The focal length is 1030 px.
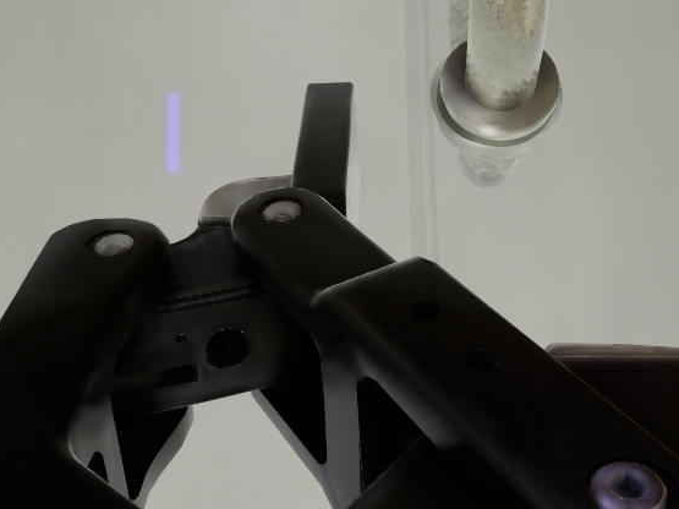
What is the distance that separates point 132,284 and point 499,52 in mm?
158

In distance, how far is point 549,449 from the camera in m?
0.08

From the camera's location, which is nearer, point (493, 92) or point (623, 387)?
point (623, 387)

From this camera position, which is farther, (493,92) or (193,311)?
(493,92)

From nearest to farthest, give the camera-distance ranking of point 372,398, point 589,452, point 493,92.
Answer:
point 589,452 → point 372,398 → point 493,92

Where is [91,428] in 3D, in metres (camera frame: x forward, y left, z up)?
(0.096, 0.023, -0.016)

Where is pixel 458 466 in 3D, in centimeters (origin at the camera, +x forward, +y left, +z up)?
(8.5, -1.0, -1.7)

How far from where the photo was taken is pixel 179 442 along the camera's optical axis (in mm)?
124

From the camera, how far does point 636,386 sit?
0.312 feet

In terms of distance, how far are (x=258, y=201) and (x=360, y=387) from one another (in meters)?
0.03

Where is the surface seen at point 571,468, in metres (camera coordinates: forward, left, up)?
(0.077, -0.017, -0.016)

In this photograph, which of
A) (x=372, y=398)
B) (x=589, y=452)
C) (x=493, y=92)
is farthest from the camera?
(x=493, y=92)

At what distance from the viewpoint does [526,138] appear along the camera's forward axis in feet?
0.89

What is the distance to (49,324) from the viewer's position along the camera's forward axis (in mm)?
101

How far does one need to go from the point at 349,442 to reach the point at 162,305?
2.6cm

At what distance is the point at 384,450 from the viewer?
0.11 m

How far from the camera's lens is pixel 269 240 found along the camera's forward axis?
0.11 metres

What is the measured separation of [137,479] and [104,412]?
18 mm

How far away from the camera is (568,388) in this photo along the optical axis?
8.4 centimetres

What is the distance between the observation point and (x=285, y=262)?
110 mm

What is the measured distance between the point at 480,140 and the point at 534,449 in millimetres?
200

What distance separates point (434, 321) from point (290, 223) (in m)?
0.03
